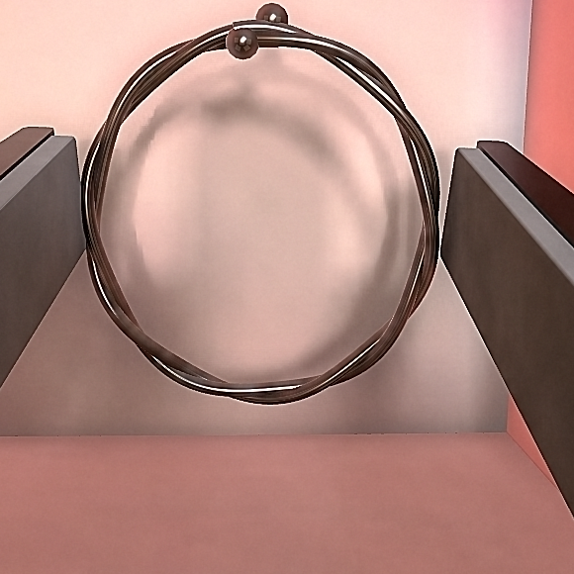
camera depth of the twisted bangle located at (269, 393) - 3.9 inches
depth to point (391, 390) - 4.9 inches
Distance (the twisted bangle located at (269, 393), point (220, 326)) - 1.0 inches
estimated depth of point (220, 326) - 4.7 inches
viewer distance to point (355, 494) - 4.1 inches
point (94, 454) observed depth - 4.5 inches
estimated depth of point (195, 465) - 4.4 inches
